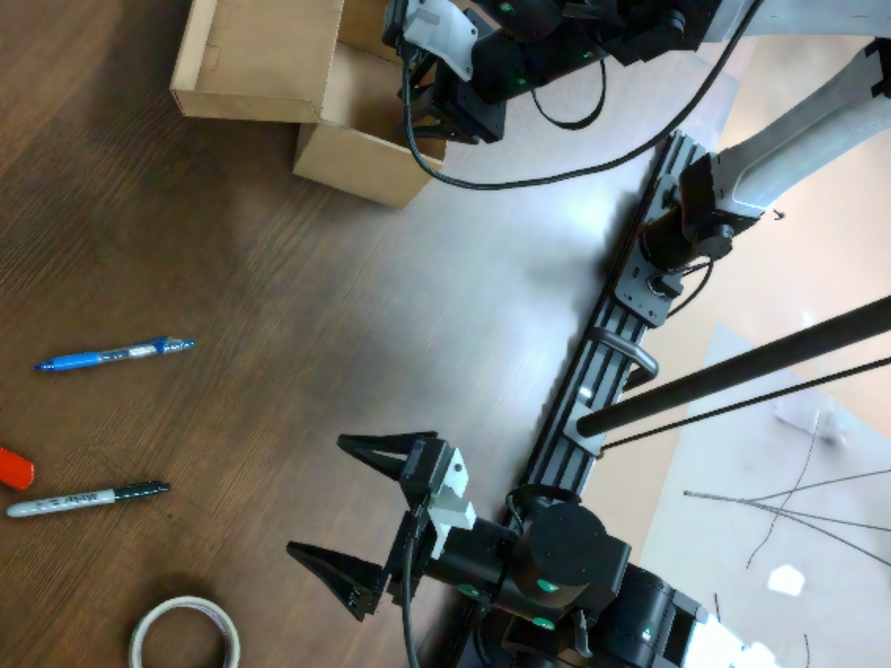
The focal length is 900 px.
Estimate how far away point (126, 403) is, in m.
0.819
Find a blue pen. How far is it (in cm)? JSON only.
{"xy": [170, 346], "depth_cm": 83.8}
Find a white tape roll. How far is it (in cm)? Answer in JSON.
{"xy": [233, 659], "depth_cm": 76.2}
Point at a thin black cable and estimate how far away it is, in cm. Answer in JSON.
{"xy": [641, 436], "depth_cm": 88.4}
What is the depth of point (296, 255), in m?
0.925
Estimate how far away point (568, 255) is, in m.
1.052
